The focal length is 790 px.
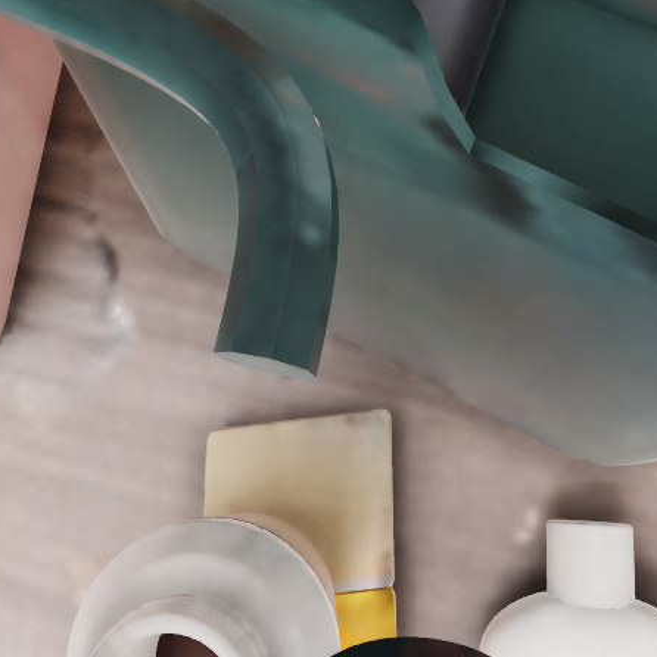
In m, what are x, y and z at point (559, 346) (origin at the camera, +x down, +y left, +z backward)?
(0.003, -0.037, -0.130)

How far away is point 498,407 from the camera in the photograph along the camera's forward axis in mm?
182

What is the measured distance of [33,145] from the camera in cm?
20.1

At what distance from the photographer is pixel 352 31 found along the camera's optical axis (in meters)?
0.077

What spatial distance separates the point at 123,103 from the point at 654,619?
14.6cm

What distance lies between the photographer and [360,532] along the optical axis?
0.180 meters

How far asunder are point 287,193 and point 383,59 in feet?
0.092

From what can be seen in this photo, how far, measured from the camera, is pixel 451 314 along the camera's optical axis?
141 millimetres

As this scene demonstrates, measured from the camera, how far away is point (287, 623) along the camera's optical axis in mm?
105

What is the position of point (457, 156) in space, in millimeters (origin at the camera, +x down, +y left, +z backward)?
(-20, -15, -91)

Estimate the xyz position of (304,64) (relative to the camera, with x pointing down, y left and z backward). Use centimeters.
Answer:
(-3.0, 0.3, -8.7)

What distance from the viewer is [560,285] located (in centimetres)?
10.9

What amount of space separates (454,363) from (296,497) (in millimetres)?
48

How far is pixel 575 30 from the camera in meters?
0.216

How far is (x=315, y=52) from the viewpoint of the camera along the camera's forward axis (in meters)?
0.083

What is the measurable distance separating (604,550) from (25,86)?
0.563ft
